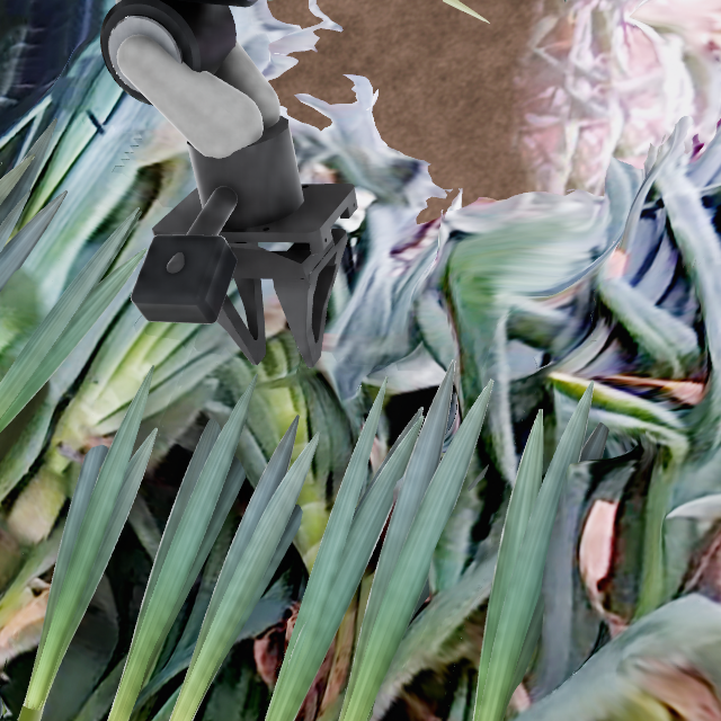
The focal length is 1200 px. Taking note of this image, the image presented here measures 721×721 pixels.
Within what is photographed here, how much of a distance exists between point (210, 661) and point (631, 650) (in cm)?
31.0

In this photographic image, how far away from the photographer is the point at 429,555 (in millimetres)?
762

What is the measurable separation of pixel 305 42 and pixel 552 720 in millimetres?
552

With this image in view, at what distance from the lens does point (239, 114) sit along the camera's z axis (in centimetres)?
62.4

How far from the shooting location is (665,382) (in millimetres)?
771

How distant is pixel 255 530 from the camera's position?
2.842 ft

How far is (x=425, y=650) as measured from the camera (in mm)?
725

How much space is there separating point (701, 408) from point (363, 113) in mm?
406

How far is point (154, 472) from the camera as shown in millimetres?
925

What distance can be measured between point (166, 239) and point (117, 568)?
38.4 cm

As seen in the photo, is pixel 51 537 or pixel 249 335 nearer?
pixel 249 335

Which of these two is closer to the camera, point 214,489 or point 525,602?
point 525,602

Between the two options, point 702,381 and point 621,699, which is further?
point 702,381

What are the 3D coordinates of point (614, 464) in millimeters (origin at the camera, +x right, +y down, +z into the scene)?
(154, 63, 730)

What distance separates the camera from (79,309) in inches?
35.14

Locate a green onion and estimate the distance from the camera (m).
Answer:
[104, 518], 0.893 m

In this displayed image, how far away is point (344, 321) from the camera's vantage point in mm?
909

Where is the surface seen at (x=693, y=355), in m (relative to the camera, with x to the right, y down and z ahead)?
(0.214, -0.003, 0.772)
